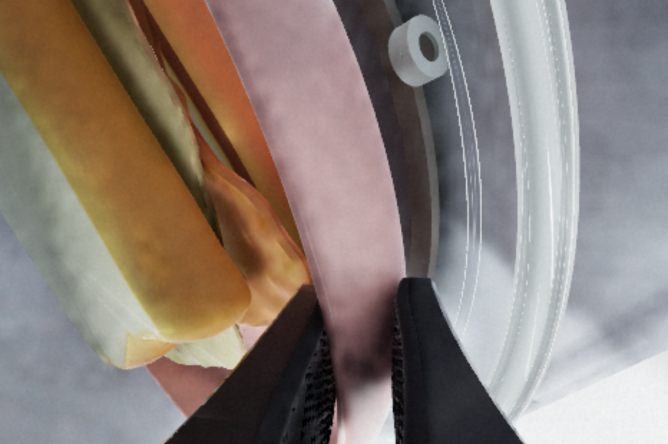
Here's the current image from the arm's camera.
<question>What's the forward offset of the bread slice located at (69, 102) from the fingertips along the tool axis?</question>
<answer>2.2 cm</answer>
<question>Is the bread slice located at (69, 102) leftwards compared to the claw? Reply YES or NO.</question>
<answer>YES</answer>
